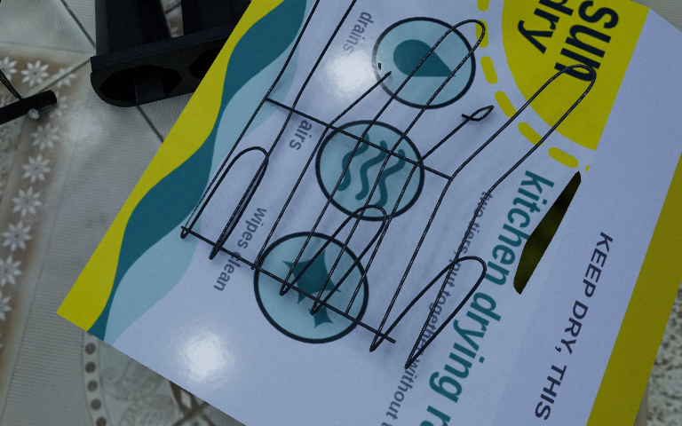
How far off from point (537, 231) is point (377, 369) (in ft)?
0.387

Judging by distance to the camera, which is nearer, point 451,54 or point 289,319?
point 289,319

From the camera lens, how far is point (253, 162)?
15.10 inches

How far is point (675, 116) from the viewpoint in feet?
1.302

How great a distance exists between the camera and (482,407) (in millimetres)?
342

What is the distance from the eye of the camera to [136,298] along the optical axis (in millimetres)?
364

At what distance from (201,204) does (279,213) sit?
0.046 meters

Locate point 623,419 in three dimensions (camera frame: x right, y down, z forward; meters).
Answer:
(0.161, 0.118, 0.368)

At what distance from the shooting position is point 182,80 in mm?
490

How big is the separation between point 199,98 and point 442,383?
22.0 cm

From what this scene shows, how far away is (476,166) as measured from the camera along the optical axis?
37.7 cm

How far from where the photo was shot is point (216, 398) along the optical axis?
348 mm

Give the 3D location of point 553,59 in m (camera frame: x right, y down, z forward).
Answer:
(0.129, -0.093, 0.392)

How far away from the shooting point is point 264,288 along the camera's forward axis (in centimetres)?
36.3

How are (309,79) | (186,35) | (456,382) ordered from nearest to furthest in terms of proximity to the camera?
(456,382)
(309,79)
(186,35)

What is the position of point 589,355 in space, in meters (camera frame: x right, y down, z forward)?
(0.139, 0.080, 0.363)

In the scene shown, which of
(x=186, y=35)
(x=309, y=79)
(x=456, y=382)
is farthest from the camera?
(x=186, y=35)

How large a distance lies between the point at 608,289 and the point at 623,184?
0.207 ft

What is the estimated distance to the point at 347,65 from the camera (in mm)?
398

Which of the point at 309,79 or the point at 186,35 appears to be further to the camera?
the point at 186,35

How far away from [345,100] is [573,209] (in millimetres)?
147

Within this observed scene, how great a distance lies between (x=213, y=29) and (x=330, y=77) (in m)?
0.113
